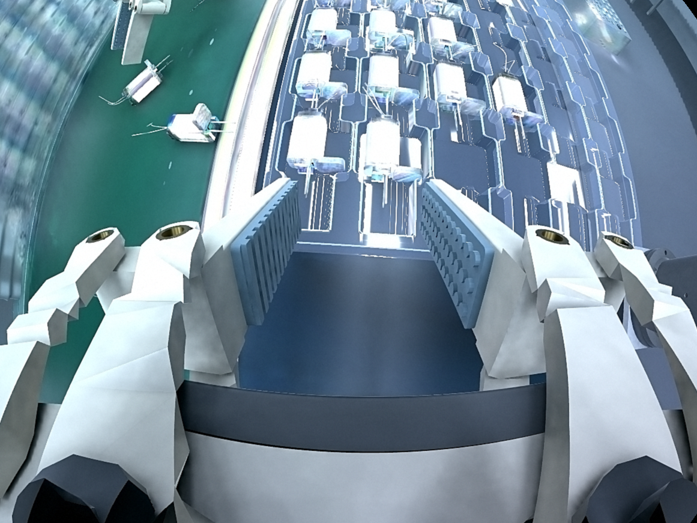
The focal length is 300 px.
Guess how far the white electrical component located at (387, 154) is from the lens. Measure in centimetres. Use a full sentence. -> Seen from the camera, the white electrical component located at (387, 154) lies at a depth of 19.8 cm.
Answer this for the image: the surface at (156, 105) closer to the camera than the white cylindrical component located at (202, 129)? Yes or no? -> No.
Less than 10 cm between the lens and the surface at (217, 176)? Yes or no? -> No.
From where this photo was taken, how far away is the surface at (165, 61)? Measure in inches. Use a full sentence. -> The z-distance from the camera to the surface at (165, 61) is 10.0 in.
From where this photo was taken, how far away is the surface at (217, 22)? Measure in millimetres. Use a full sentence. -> The range from the camera to the surface at (217, 22) is 260 mm.
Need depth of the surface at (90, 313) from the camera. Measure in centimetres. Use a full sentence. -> From the viewpoint of this photo, the surface at (90, 313) is 22.0 cm away.
